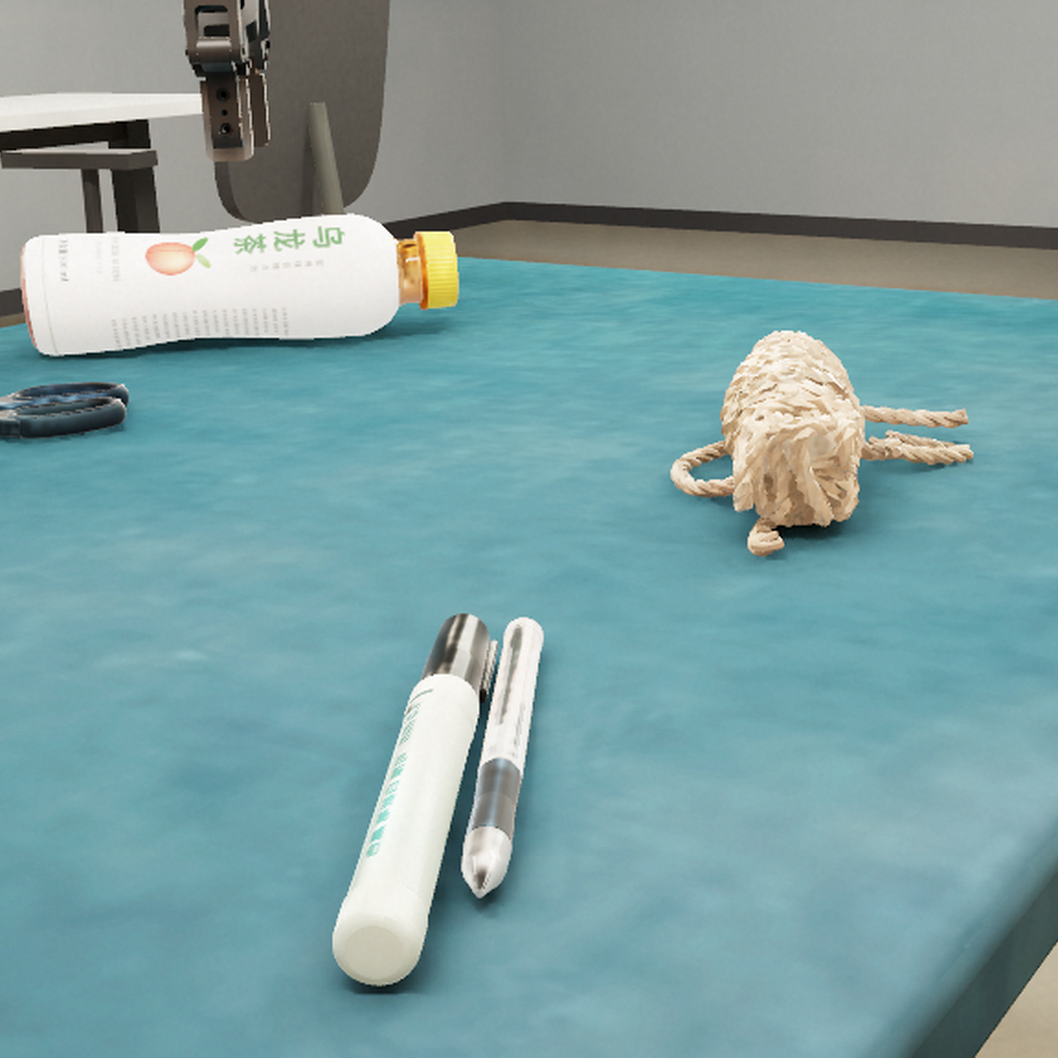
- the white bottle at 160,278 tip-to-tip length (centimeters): 20.3
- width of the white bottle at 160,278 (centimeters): 5.4
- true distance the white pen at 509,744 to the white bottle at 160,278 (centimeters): 53.8
